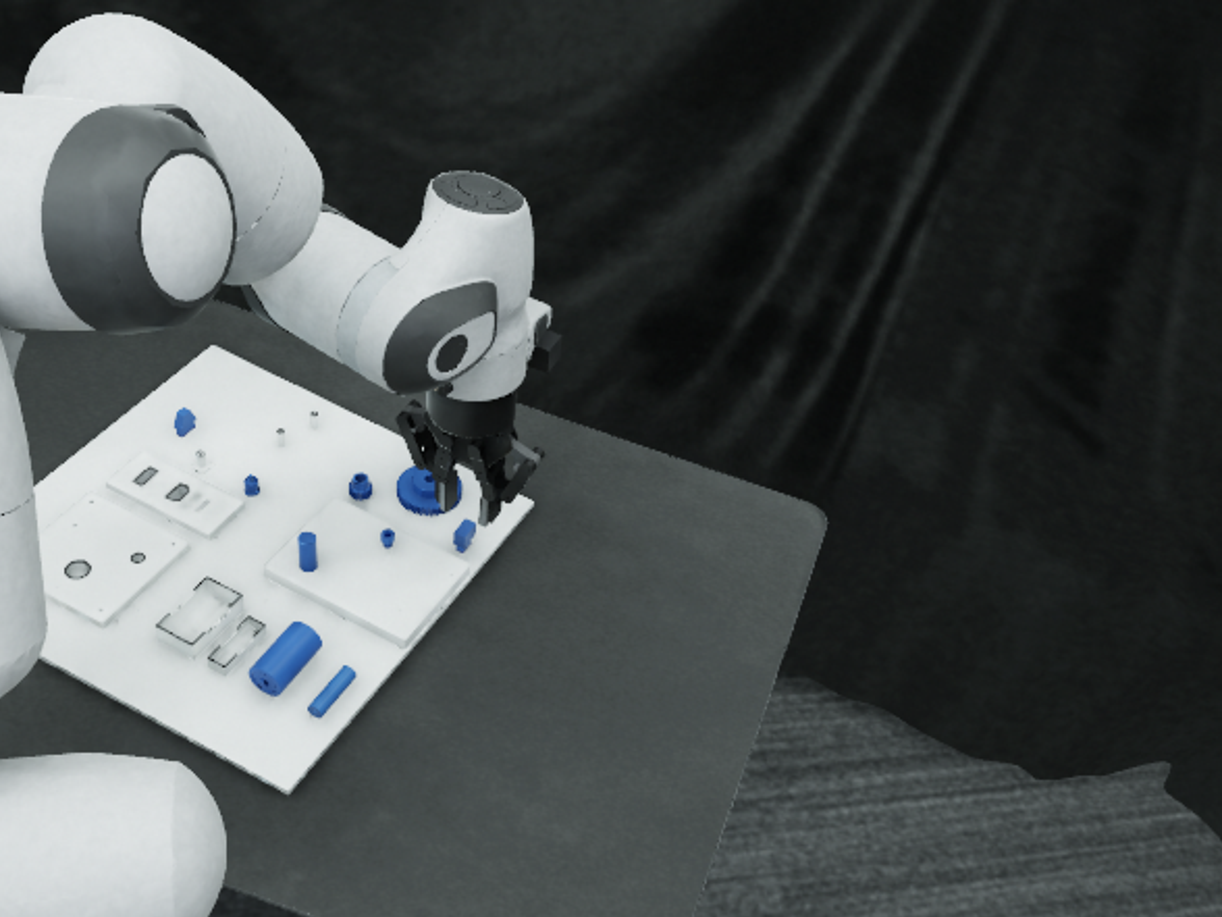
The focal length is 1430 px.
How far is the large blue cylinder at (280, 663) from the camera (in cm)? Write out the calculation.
Actual size ~ 6.6 cm
Opposite edges: (259, 688), (312, 628)
Apparent size = sqrt((312 - 259)**2 + (688 - 628)**2) = 80 px
Depth = focal length * actual size / apparent size = 1430 * 6.6 / 80 = 118.0 cm
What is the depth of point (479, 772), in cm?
120.2
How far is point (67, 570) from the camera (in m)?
1.248
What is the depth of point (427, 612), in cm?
127.8
